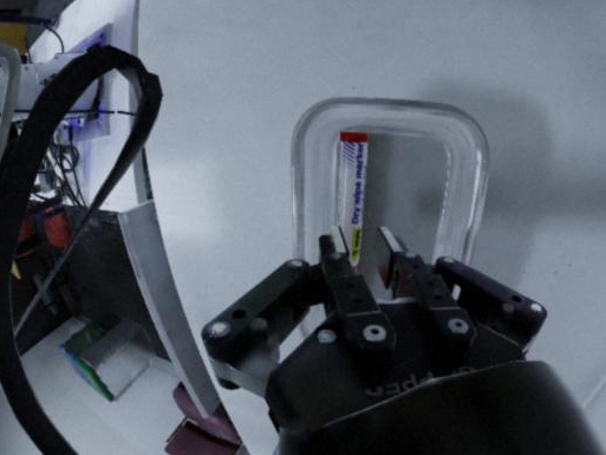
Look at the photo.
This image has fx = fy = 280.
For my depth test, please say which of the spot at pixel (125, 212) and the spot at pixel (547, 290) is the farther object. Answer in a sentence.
Between the spot at pixel (125, 212) and the spot at pixel (547, 290), the object deeper in the scene is the spot at pixel (125, 212).
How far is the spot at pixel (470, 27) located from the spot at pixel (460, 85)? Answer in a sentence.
Between the spot at pixel (470, 27) and the spot at pixel (460, 85), the distance is 46 mm.
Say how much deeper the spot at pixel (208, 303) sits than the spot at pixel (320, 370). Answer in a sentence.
Subtracting the depth of the spot at pixel (320, 370) from that of the spot at pixel (208, 303) gives 235 mm.
